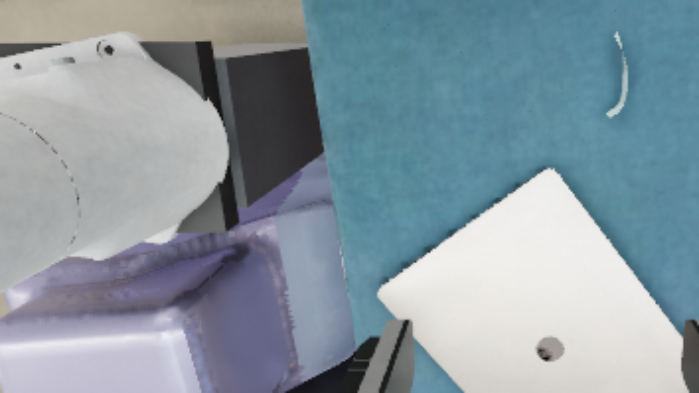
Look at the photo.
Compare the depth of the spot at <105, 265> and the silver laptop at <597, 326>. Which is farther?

The spot at <105, 265>

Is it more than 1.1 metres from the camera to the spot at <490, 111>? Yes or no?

No

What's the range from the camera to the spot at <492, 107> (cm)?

Approximately 42.7 centimetres

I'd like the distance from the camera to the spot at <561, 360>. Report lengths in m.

Approximately 0.475 metres

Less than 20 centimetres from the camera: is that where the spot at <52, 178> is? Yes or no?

No

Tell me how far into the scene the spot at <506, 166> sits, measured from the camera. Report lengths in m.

Approximately 0.441 metres

